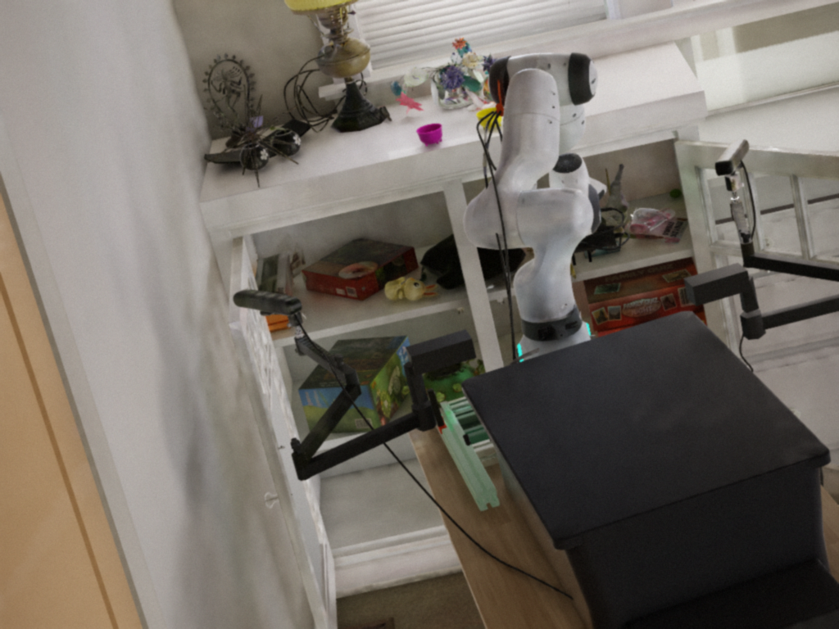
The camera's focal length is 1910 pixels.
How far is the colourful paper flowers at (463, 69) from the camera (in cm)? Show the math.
Actual span ≈ 15.4 cm
Edge pixels: (461, 106), (465, 41)
Apparent span = √((465 - 461)² + (106 - 41)²) = 65 px
Depth = focal length × actual span / apparent span = 1910 × 15.4 / 65 = 452.5 cm
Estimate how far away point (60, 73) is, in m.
3.13
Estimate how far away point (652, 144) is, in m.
4.76
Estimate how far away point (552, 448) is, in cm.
315.1
